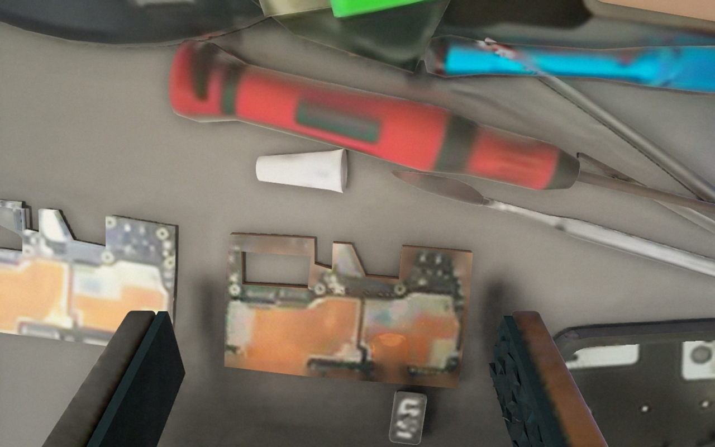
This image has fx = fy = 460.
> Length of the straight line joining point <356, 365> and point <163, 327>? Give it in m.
0.055 m
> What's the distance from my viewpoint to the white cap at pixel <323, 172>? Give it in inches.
4.5 in
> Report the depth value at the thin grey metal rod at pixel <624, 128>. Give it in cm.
11.7 cm
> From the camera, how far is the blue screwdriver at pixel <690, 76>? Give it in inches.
4.3 in
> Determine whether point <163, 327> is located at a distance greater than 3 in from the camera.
yep
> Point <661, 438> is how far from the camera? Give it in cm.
13.4 cm
